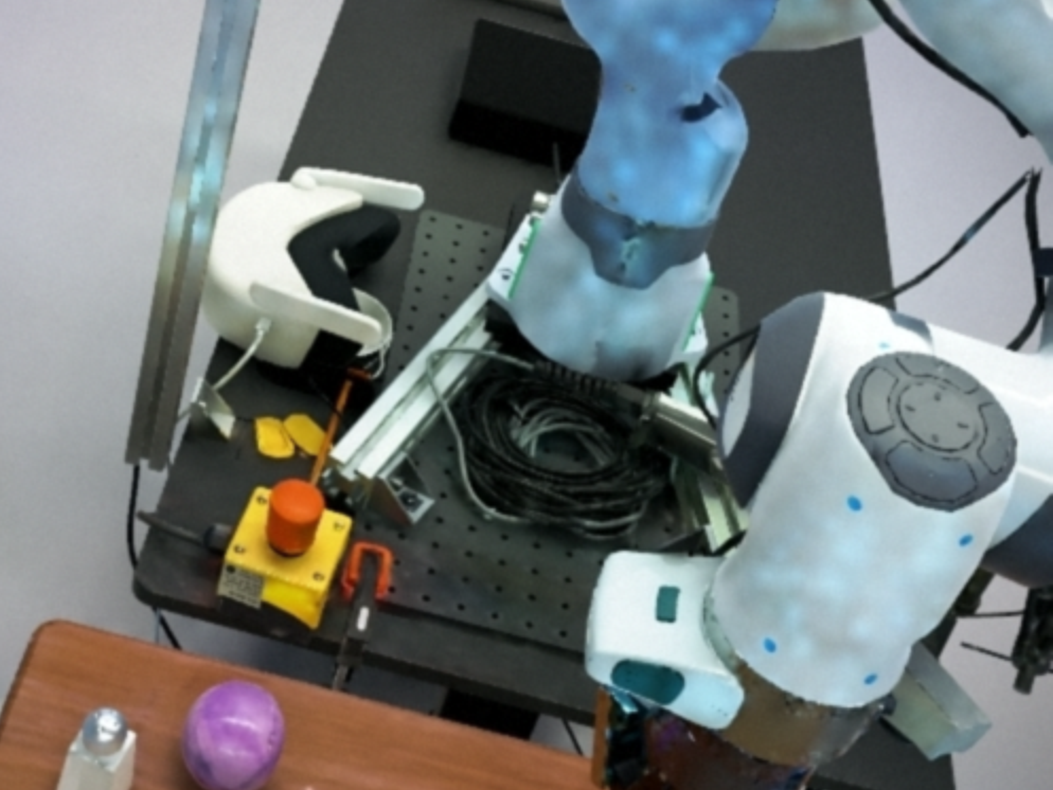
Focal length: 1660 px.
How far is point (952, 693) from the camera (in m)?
0.778
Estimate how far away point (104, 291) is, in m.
2.416
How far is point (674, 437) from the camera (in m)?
1.264
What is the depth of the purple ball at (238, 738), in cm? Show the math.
Physical size ≈ 5.9 cm
Endpoints: (182, 738), (283, 738)
Size in the image = 283 - 182 = 101 px
Depth = focal length · physical size / size in the image = 1660 · 5.9 / 101 = 97.0 cm
